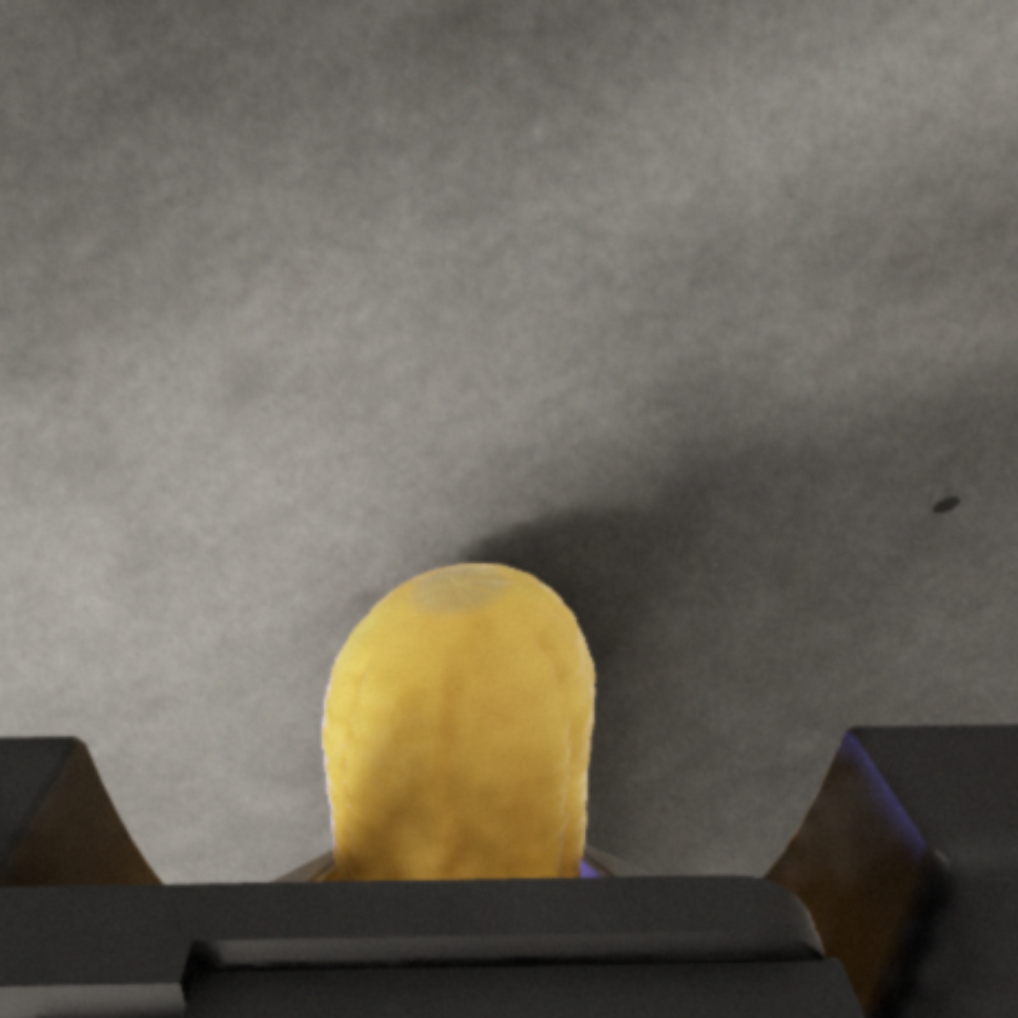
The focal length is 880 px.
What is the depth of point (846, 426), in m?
0.159
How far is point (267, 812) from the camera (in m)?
0.177
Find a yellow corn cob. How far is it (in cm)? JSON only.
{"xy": [451, 697], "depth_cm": 11.9}
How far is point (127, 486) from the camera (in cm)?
16.1
